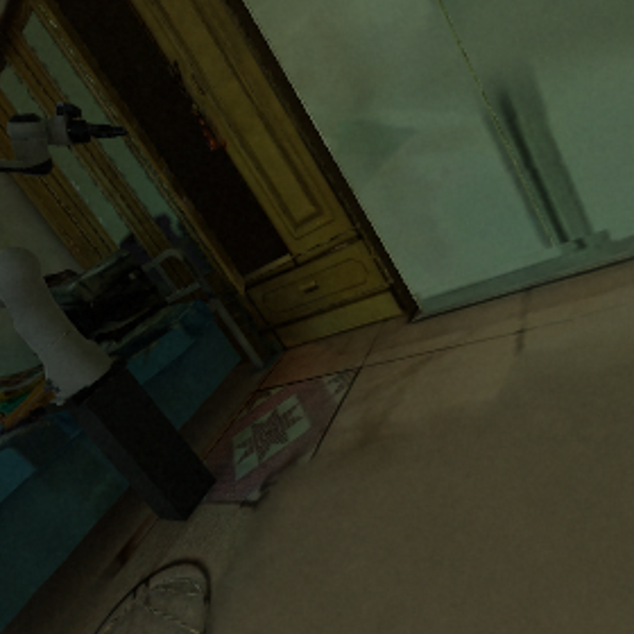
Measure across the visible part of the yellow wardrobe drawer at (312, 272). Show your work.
True span ≈ 22.5 cm
Edge pixels: (303, 253), (327, 305)
Apparent span = √((327 - 303)² + (305 - 253)²) = 57 px
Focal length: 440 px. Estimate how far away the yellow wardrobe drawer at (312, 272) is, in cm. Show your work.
Depth = focal length × true span / apparent span = 440 × 22.5 / 57 = 173.7 cm
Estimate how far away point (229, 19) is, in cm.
130.7
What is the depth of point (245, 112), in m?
1.432
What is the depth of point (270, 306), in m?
1.838
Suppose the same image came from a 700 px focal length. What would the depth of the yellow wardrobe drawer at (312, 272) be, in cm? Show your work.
Depth = focal length × true span / apparent span = 700 × 22.5 / 57 = 276.3 cm
